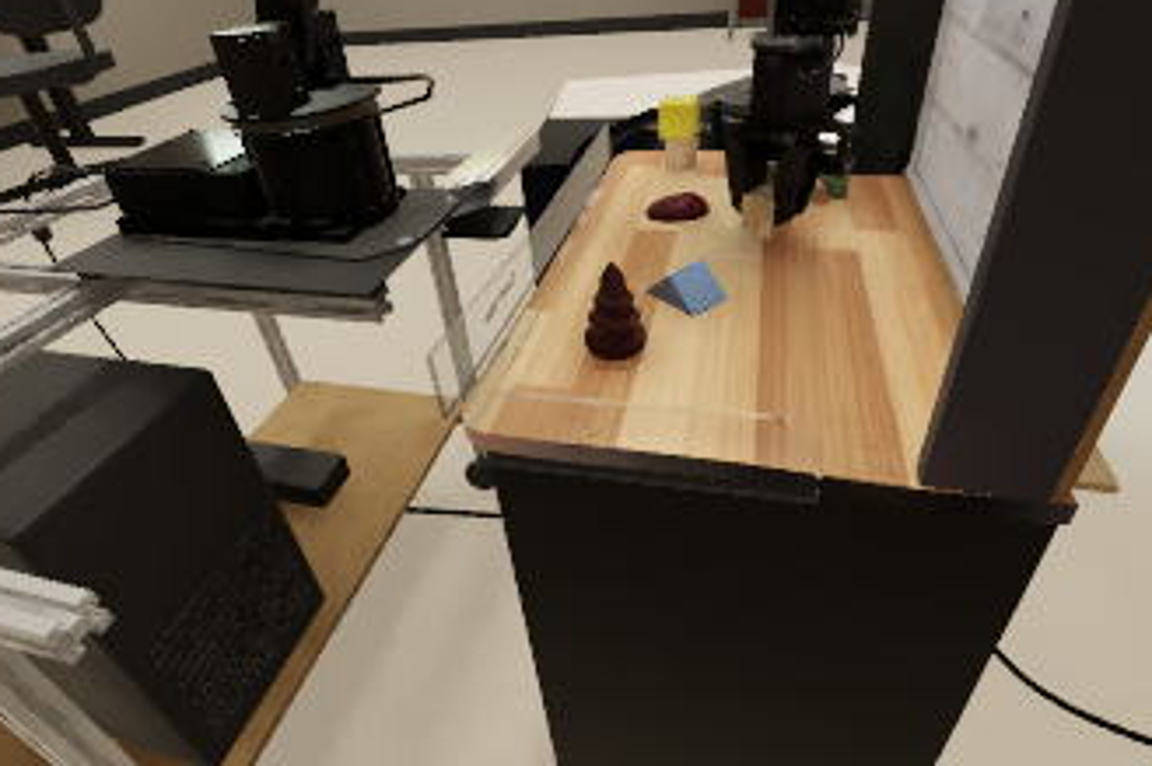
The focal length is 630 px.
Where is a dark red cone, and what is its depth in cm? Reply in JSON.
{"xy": [618, 341], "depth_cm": 32.4}
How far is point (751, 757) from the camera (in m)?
0.402
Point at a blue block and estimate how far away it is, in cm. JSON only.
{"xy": [677, 288], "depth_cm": 36.1}
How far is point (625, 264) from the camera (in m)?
0.421
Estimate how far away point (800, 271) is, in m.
0.393
